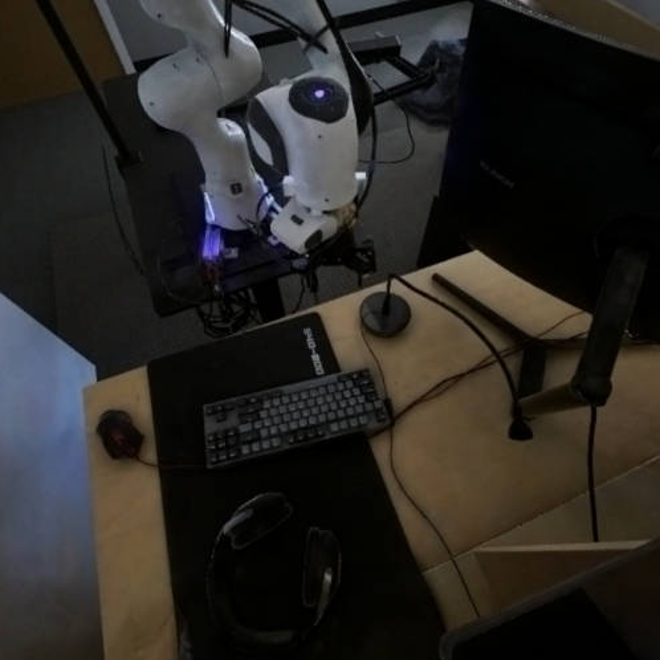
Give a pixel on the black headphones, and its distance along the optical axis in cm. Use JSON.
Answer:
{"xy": [320, 559], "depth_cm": 59.4}

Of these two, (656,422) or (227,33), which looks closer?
(227,33)

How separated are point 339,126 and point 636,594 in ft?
1.525

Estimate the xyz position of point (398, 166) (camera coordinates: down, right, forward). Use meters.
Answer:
(-0.985, 0.411, 2.356)

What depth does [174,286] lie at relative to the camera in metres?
1.025

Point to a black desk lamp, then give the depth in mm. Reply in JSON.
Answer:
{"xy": [399, 317], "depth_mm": 899}

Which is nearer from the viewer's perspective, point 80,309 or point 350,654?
point 350,654

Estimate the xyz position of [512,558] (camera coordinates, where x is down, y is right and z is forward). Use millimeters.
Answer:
(304, 242, 521)

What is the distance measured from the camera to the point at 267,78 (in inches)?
59.28

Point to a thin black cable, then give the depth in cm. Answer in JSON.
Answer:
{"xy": [590, 471], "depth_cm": 53.9}

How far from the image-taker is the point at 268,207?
1049 millimetres

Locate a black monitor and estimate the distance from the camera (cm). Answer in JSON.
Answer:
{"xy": [546, 154], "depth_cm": 56.9}

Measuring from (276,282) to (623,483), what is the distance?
3.082 feet

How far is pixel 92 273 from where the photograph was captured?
199.8cm

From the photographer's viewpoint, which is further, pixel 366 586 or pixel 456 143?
pixel 456 143

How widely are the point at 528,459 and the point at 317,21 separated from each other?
0.798 m

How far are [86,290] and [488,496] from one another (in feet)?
6.539

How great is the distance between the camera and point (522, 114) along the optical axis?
0.564m

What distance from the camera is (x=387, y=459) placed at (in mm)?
763

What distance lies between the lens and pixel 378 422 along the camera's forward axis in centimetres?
76.9

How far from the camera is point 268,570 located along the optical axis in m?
0.672
